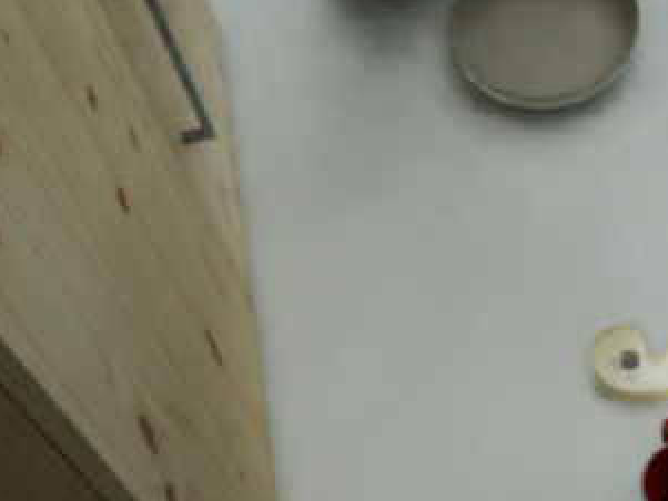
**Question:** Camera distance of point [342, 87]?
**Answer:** The depth is 5.8 ft.

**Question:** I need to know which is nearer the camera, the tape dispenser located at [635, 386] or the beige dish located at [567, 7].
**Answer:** That's the tape dispenser.

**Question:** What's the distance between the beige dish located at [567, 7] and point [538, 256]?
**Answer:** My estimate is 1.1 ft.

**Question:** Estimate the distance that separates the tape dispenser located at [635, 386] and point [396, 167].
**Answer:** Roughly 1.3 ft in a straight line.

